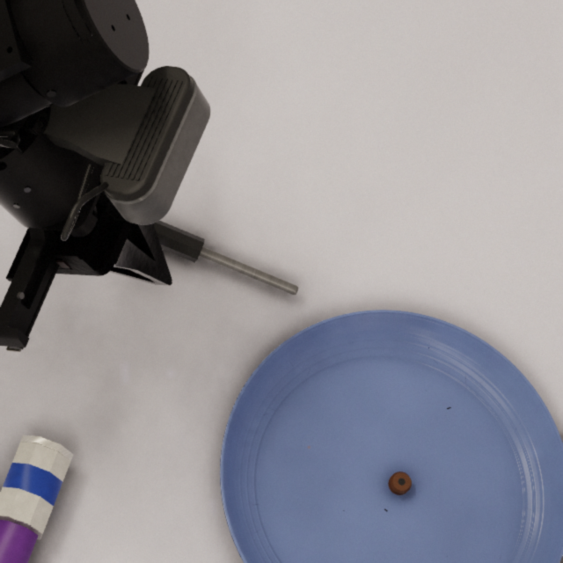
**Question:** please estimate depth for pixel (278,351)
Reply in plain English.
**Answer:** It's about 1192 mm away.

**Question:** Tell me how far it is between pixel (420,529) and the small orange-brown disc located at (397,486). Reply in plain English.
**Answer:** About 27 mm.

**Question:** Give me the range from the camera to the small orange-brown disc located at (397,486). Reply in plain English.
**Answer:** Somewhere near 1188 mm.

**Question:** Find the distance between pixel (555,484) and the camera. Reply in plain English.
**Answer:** Looks like 1204 mm.

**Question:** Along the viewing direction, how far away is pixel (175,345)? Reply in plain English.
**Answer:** The depth is 1202 mm.

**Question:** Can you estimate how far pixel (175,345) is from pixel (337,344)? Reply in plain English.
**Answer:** roughly 89 mm

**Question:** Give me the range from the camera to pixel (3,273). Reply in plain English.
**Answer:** 1196 mm from the camera.

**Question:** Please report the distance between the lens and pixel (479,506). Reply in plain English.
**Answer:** The camera is 1202 mm from pixel (479,506).

